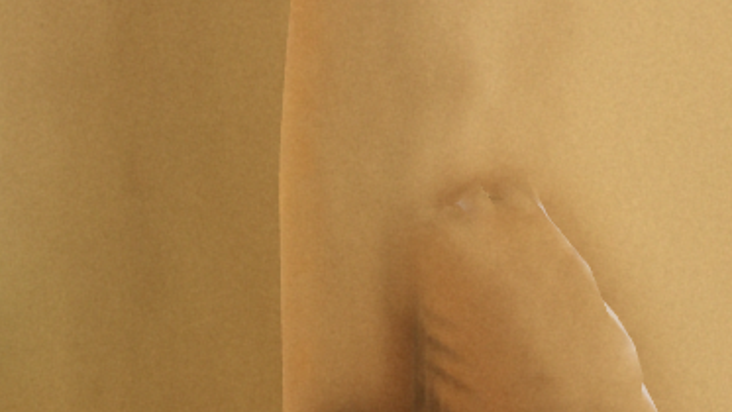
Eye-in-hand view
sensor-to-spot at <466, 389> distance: 7 centimetres
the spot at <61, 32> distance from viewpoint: 14 centimetres
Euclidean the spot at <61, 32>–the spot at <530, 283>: 9 centimetres
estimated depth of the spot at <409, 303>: 7 centimetres
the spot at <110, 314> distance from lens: 16 centimetres
